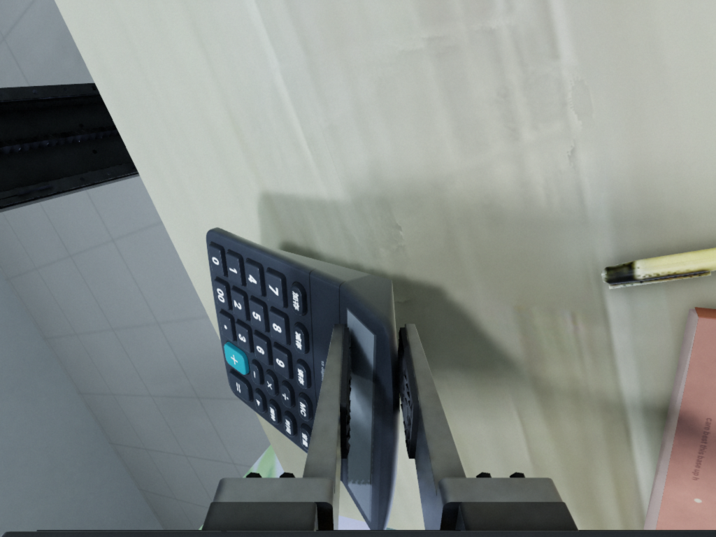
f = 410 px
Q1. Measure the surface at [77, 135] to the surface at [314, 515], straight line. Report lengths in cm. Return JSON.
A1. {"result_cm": 67.1}

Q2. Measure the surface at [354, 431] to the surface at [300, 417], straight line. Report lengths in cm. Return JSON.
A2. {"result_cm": 5.1}

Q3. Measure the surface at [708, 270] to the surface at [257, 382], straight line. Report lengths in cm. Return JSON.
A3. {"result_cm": 22.7}

